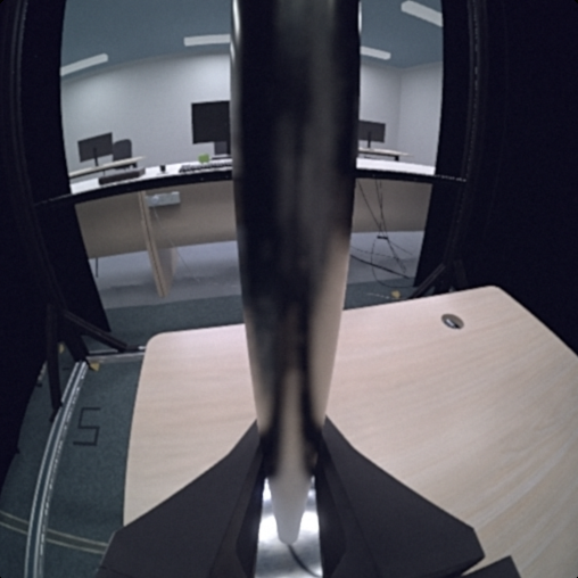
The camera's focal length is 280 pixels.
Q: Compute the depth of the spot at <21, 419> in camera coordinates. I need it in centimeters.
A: 70.3cm
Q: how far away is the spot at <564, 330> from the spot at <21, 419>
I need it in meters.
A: 2.431m
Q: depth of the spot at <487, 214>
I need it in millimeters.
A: 1313mm
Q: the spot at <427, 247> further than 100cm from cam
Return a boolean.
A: true
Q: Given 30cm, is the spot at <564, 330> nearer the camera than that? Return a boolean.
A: false
